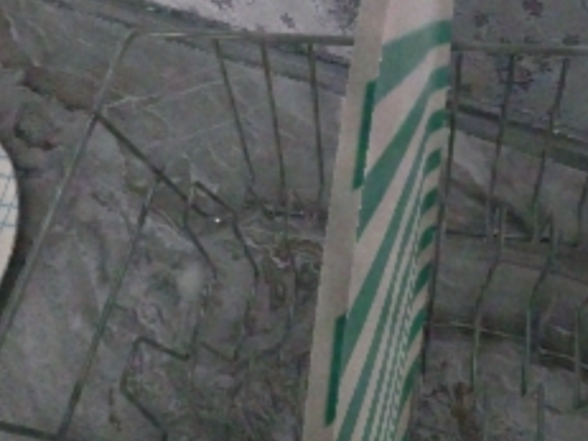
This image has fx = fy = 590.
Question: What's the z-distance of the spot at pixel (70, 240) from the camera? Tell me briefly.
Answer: Roughly 40.2 cm from the viewpoint.

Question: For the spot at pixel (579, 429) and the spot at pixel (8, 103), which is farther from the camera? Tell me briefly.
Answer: Probably the spot at pixel (8, 103).

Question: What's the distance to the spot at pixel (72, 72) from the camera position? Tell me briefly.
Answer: Looks like 47.4 cm.

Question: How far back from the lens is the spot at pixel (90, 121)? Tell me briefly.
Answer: 29.6 cm.

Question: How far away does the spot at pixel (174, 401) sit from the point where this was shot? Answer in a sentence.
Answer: It's roughly 33.9 cm from the lens.

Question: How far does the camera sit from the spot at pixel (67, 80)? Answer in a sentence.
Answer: It's about 47.1 cm away.

